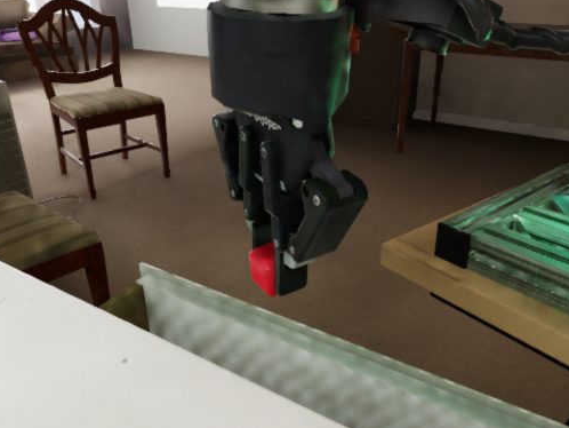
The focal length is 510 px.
distance the red cube at column 265, row 270 to point column 93, row 413	4.9 inches
far object the red cube at column 265, row 270 vs point column 400, row 252	Point column 400, row 252
lens-to-point column 387, row 419 distance	17.2 inches
point column 469, row 13 compared to point column 373, row 303, nearer	Point column 469, row 13
